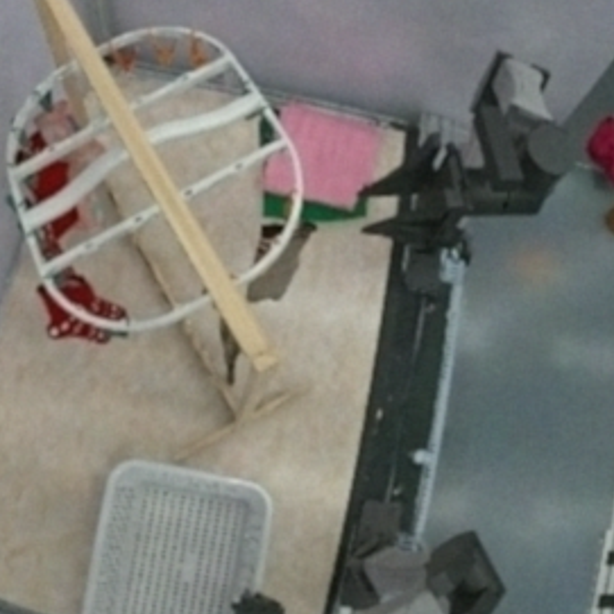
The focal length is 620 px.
What is the range offset of the white plastic basket at pixel column 137, row 472 behind the white hanger at pixel column 23, row 211 in cm? A rough figure will do. 28 centimetres.
Please report the distance between the lens and pixel column 388, row 211. (Unit: cm) A rough figure will do. 124 centimetres.
Which is at less depth: pixel column 155, row 574 or the wooden rack at pixel column 218, row 277? The wooden rack at pixel column 218, row 277.
